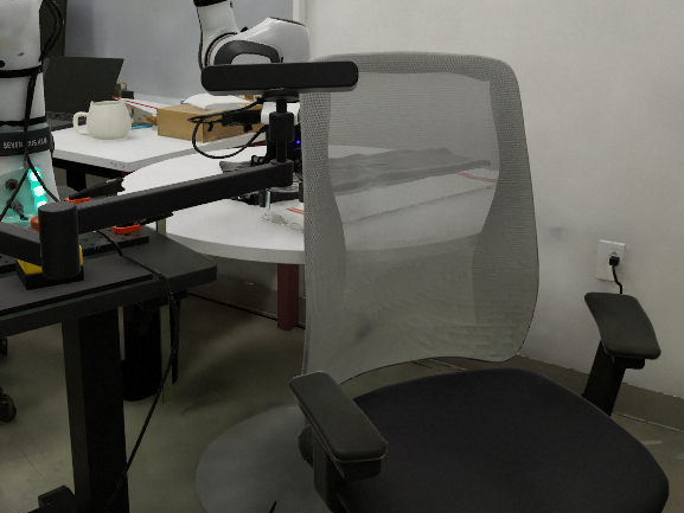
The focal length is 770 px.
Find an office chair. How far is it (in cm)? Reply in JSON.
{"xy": [471, 277], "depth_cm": 140.4}
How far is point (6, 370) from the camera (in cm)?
237.4
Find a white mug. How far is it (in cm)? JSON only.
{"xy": [110, 120], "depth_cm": 217.1}
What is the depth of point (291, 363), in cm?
247.8
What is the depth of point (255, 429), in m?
2.076
